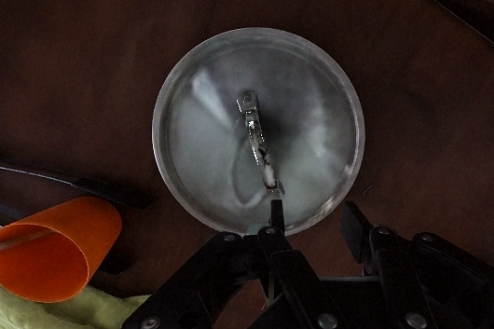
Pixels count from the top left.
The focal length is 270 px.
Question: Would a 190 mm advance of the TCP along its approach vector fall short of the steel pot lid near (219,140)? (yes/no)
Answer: No

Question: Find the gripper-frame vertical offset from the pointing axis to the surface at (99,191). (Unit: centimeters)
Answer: Down by 2.2 cm

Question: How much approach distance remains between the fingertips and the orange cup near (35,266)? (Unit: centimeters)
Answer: 6.7 cm

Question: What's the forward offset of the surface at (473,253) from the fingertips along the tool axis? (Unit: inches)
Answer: 5.2 in

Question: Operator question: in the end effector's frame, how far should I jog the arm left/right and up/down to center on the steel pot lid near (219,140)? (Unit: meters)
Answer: Left by 0.069 m; up by 0.029 m

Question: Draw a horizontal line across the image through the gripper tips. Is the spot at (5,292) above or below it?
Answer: Below

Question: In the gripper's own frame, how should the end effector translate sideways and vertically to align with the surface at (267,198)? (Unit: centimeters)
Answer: Left by 2.7 cm; down by 2.9 cm

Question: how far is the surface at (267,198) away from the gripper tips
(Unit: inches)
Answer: 3.9 in

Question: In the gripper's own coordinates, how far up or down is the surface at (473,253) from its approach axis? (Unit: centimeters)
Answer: Down by 13.7 cm

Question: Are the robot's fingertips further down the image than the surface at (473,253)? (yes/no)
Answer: No

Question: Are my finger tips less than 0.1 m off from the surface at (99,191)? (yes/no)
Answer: No

